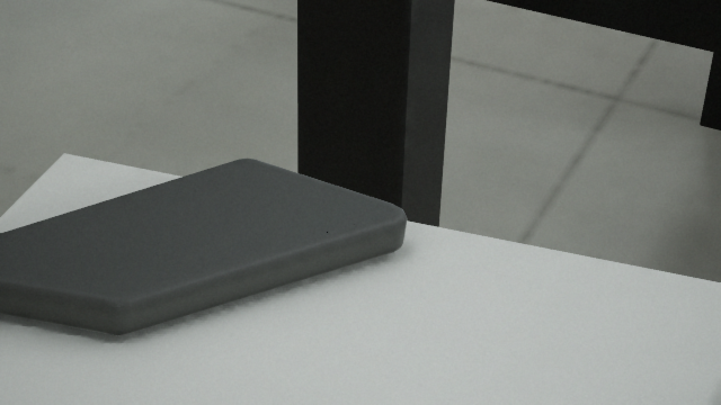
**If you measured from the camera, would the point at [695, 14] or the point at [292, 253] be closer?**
The point at [292, 253].

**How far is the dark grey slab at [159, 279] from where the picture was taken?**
0.247 m.

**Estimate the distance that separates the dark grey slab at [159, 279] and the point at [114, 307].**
0.010 m.

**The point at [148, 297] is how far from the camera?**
0.244 m.

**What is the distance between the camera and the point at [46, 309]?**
0.247 m.

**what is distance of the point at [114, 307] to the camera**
0.242 m.

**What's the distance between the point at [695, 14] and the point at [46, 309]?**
0.314 m.

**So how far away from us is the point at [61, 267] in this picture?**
0.250 m.

